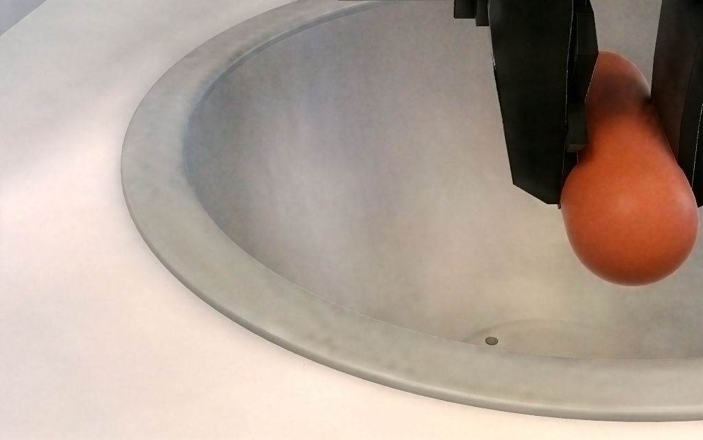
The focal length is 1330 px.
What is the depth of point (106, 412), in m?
0.178
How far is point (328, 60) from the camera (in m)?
0.293
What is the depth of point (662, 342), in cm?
28.4
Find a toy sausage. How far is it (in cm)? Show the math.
Location: (608, 215)
Edge pixels: (561, 193), (671, 148)
Apparent span = √((671 - 561)² + (193 - 148)²) = 119 px
Real span ≈ 2.0 cm
Distance = focal length · real span / apparent span = 1330 · 2.0 / 119 = 22.4 cm
